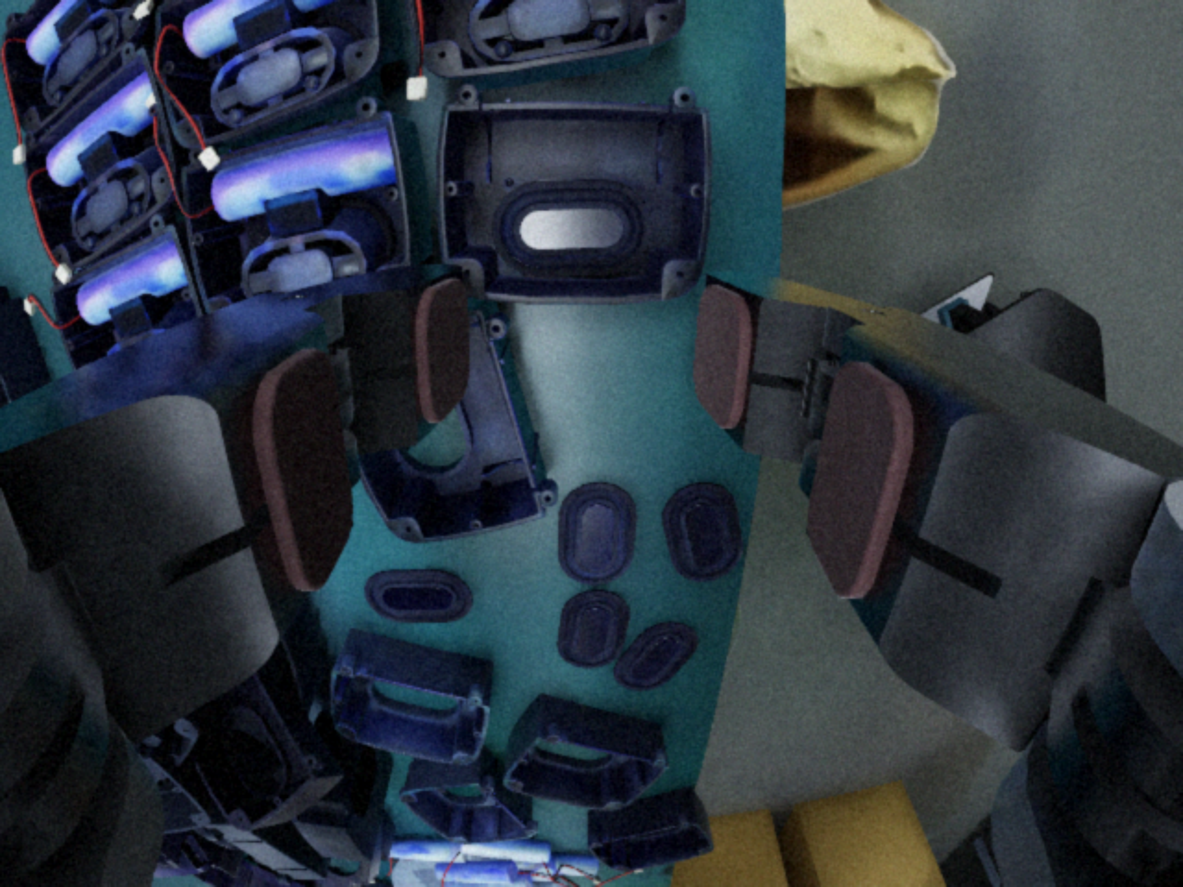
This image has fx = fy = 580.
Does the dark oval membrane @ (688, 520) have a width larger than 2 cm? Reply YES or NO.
YES
